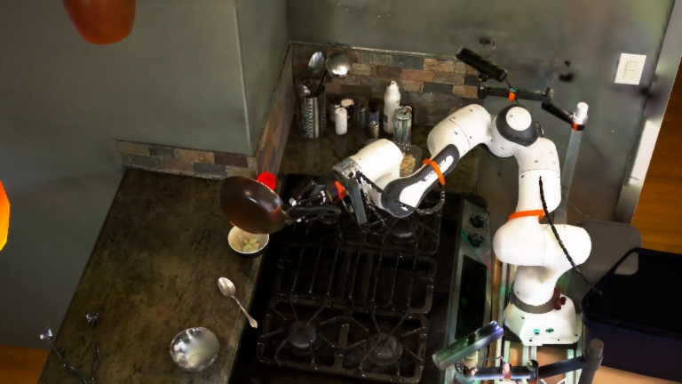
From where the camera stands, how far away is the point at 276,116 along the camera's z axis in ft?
10.236

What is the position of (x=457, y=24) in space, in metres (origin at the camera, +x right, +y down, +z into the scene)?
(0.358, -0.513, 3.095)

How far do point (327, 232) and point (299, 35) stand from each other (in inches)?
25.48

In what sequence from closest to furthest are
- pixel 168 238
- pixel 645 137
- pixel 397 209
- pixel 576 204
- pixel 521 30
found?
pixel 397 209
pixel 168 238
pixel 521 30
pixel 645 137
pixel 576 204

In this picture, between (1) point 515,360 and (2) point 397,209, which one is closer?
(2) point 397,209

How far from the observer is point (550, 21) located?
9.952 ft

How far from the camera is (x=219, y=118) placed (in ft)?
9.248

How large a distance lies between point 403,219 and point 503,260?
47.7cm

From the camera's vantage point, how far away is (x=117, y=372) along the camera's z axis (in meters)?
2.548

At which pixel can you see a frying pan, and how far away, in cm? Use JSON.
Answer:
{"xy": [241, 207], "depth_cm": 259.4}

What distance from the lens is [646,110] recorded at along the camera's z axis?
3.201 m

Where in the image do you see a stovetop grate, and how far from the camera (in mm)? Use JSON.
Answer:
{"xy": [373, 310], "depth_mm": 2836}

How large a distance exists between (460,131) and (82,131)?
1103 millimetres

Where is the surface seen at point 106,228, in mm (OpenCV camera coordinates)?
(-667, 102, 2868)

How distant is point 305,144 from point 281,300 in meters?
0.666

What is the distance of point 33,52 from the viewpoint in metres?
2.751

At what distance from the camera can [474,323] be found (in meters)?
2.886

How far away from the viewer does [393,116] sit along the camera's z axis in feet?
10.608

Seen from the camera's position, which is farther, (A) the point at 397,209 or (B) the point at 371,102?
(B) the point at 371,102
